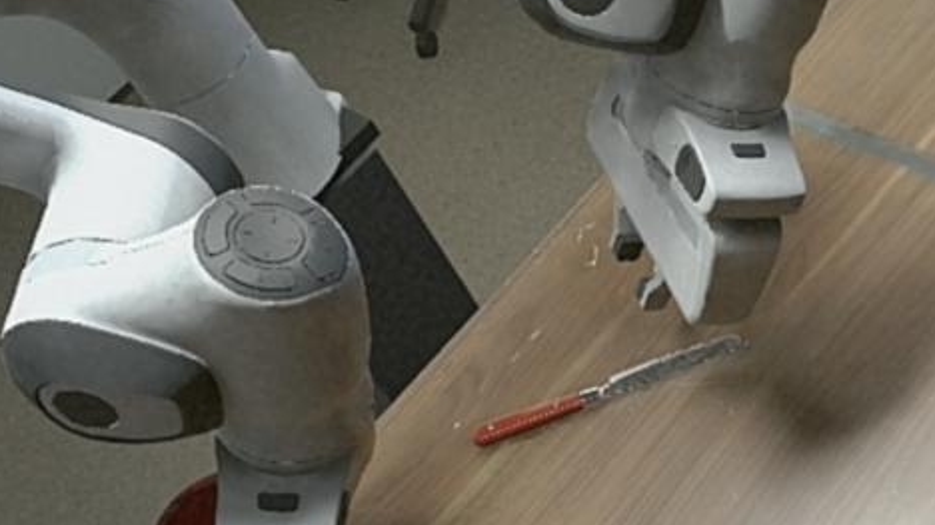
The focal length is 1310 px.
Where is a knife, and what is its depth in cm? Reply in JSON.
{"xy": [668, 362], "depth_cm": 94.5}
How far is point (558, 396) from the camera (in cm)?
96.8
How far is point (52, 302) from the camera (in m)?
0.617
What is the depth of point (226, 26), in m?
1.075
